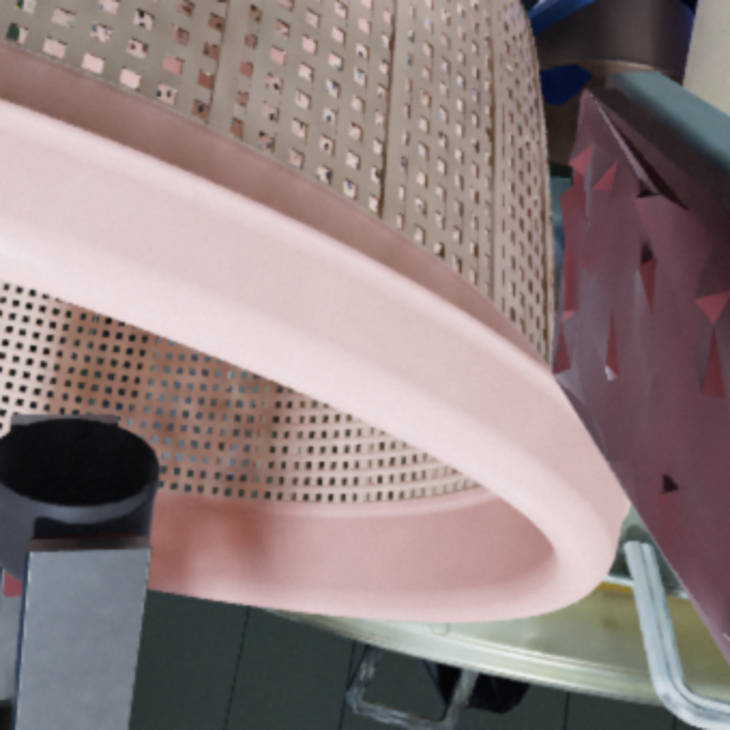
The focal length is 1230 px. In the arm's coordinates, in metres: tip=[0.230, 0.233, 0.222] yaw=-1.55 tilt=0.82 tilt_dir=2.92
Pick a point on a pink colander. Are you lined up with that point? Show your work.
Pink colander: pixel (138, 205)
Spot straight below the gripper: above the picture
Gap right in the picture ≈ -0.013 m
Gap up in the picture ≈ -0.076 m
Picture right, in the arm's axes = (cos(yaw), sin(yaw)) = (cos(-1.55), sin(-1.55)) = (0.021, -1.000)
Picture up, in the arm's axes = (-sin(yaw), cos(yaw)) = (1.000, 0.021)
Move = gap right * picture right + gap up * picture up = -0.013 * (0.021, -1.000) + (-0.076) * (1.000, 0.021) = (-0.076, 0.011) m
Target = tip + move = (0.230, 0.233) + (-0.076, 0.011) = (0.154, 0.244) m
Distance to move = sqrt((-0.076)^2 + 0.011^2) = 0.077 m
Lined up (within 0.02 m)? 0.077 >= 0.02, so no
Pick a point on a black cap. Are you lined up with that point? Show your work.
Black cap: pixel (95, 479)
Spot straight below the gripper: above the picture
Gap right in the picture ≈ -0.020 m
Gap up in the picture ≈ -0.180 m
Picture right, in the arm's axes = (cos(yaw), sin(yaw)) = (cos(-1.55), sin(-1.55)) = (0.021, -1.000)
Picture up, in the arm's axes = (-sin(yaw), cos(yaw)) = (1.000, 0.021)
Move = gap right * picture right + gap up * picture up = -0.020 * (0.021, -1.000) + (-0.180) * (1.000, 0.021) = (-0.180, 0.016) m
Target = tip + move = (0.230, 0.233) + (-0.180, 0.016) = (0.050, 0.249) m
Distance to move = sqrt((-0.180)^2 + 0.016^2) = 0.181 m
Lined up (within 0.02 m)? 0.181 >= 0.02, so no
